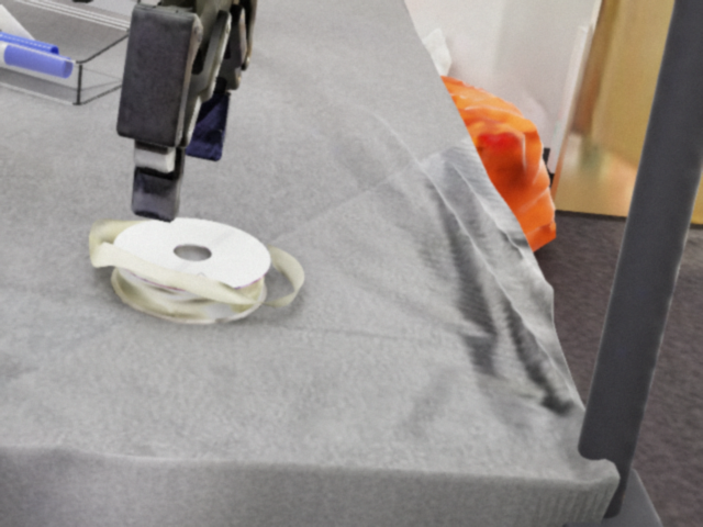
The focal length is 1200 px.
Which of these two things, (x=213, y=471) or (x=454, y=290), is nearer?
(x=213, y=471)

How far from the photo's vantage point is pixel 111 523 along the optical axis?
0.521m

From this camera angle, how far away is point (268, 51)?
3.390 feet

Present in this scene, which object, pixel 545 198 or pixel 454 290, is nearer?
pixel 454 290

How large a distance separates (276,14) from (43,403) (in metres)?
0.683

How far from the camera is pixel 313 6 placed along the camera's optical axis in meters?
1.186

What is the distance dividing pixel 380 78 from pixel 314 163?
214 mm

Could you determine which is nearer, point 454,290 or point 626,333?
point 626,333

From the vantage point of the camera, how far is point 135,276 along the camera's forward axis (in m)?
0.603

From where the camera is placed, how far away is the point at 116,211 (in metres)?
0.710

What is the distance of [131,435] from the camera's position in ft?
1.695

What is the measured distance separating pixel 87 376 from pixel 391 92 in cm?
49.4

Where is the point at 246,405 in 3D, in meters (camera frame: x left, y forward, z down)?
(0.048, 0.549, 0.065)

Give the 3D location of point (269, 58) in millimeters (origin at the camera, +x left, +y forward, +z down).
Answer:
(69, 1014, -173)

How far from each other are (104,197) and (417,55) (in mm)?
442

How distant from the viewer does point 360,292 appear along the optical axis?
663 millimetres

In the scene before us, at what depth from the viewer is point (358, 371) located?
0.589m

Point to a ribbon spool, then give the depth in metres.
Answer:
[219, 270], 0.620 metres
